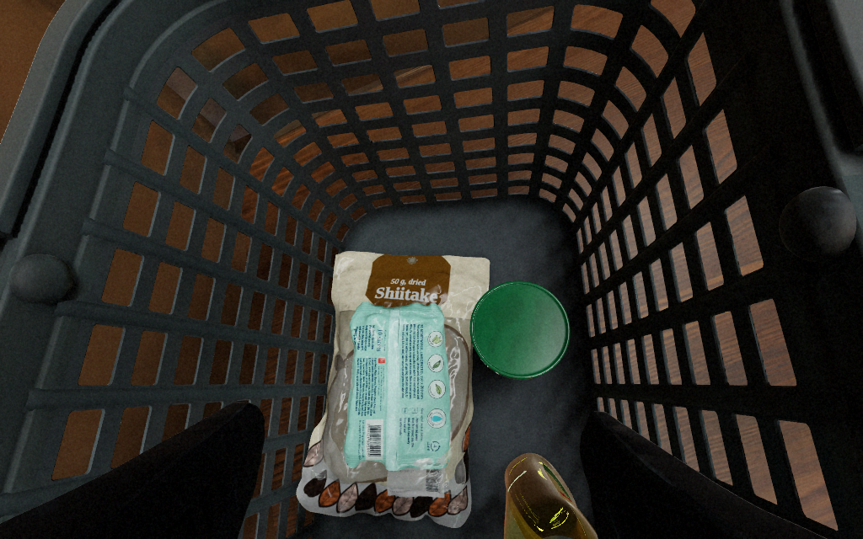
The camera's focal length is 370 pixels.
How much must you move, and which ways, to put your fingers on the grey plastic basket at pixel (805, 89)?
105mm to the right / 80mm up / 39mm forward
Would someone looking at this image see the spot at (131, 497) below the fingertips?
yes
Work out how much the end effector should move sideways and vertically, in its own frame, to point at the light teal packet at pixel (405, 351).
15mm to the left / 98mm down
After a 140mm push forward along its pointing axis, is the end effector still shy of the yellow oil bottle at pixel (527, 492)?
no
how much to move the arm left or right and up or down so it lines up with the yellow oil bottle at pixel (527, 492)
58mm to the right / 123mm down
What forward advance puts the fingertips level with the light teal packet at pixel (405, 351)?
172mm
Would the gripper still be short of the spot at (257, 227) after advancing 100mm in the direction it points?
yes
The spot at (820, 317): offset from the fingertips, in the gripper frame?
107mm to the right / 24mm up / 13mm forward
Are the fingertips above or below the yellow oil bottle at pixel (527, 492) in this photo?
above
